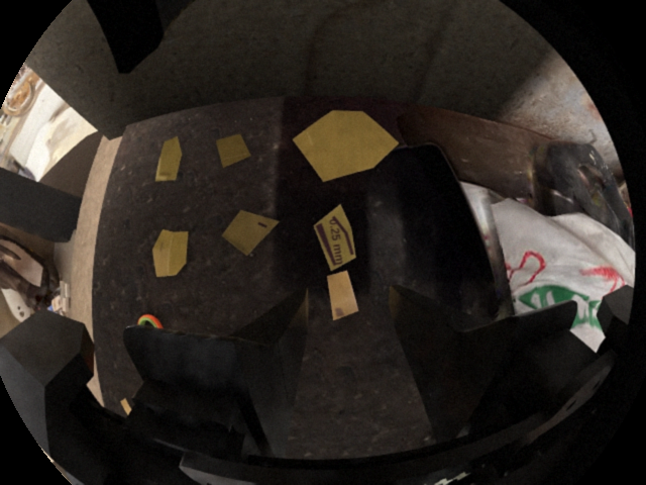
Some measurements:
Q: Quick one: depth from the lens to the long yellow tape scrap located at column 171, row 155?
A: About 17.8 cm
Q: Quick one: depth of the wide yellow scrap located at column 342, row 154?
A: About 17.7 cm
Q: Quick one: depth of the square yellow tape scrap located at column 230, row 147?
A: About 17.9 cm
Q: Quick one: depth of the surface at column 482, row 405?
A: About 4.3 cm
